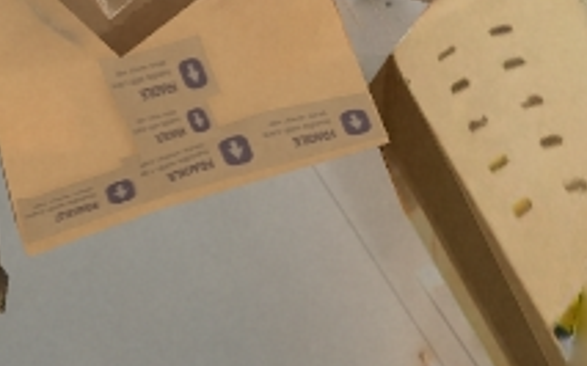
the spot at (522, 12) depth (from camera)	327 cm.
the spot at (527, 152) depth (from camera)	327 cm.
depth to the spot at (70, 9)	301 cm.
the spot at (472, 42) depth from viewpoint	323 cm.
range the spot at (522, 12) to the spot at (70, 9)	55 cm.
